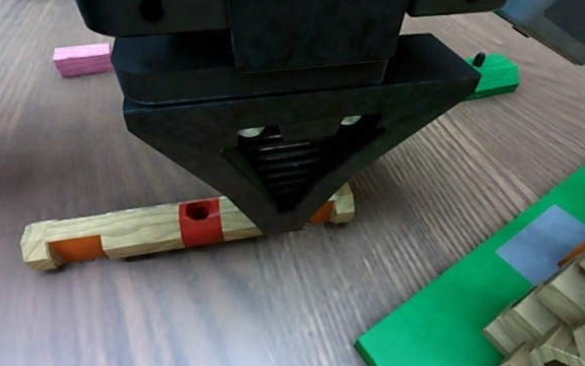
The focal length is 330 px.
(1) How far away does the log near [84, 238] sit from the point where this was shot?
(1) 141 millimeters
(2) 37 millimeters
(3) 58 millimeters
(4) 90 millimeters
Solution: (1)
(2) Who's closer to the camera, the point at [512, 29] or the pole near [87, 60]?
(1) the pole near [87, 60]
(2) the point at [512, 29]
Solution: (1)
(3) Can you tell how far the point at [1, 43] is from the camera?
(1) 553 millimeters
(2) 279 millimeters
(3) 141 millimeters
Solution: (2)
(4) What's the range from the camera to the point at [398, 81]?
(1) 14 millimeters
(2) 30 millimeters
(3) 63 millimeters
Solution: (3)
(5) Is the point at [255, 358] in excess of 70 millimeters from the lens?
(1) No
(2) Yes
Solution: (2)
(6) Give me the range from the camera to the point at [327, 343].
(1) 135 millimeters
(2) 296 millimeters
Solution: (1)
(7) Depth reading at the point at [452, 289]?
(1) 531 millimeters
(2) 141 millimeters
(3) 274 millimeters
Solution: (2)
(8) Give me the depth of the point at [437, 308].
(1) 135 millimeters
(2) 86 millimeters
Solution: (1)
